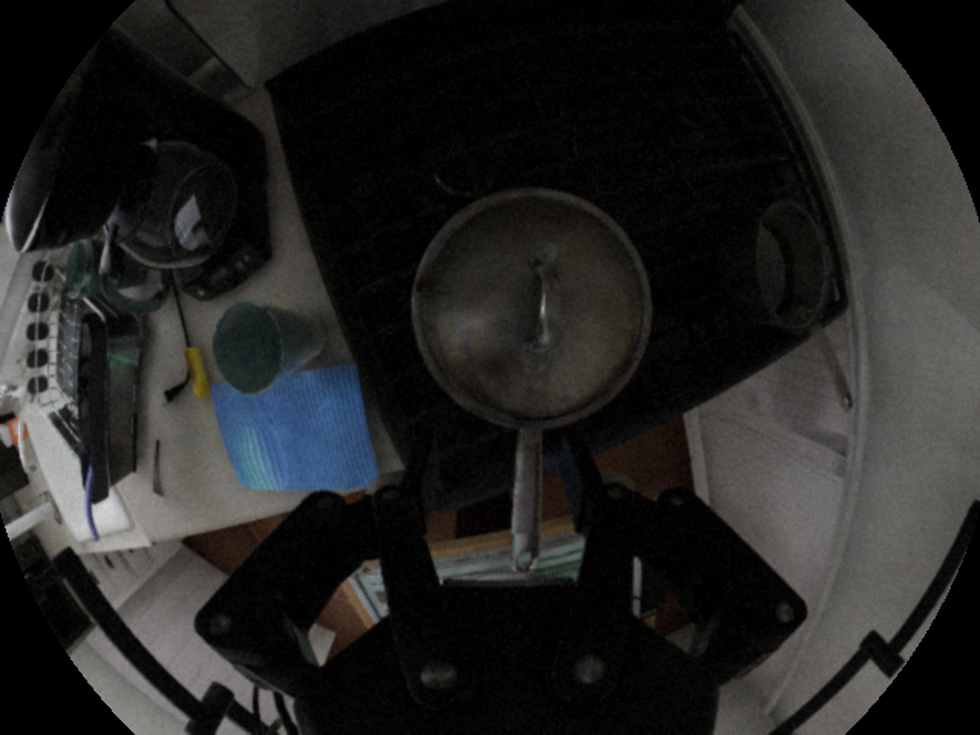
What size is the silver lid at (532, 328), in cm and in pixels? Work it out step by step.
True size: about 19.4 cm
Opposite edges: (532, 188), (532, 430)
Size in the image = 430 - 188 = 242 px
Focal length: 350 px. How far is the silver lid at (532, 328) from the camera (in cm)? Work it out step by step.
Distance = focal length * true size / size in the image = 350 * 19.4 / 242 = 28.1 cm
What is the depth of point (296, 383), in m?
0.369
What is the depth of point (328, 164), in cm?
37.4
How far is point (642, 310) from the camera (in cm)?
27.2
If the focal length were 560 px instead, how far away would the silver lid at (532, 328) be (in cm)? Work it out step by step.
Distance = focal length * true size / size in the image = 560 * 19.4 / 242 = 44.9 cm
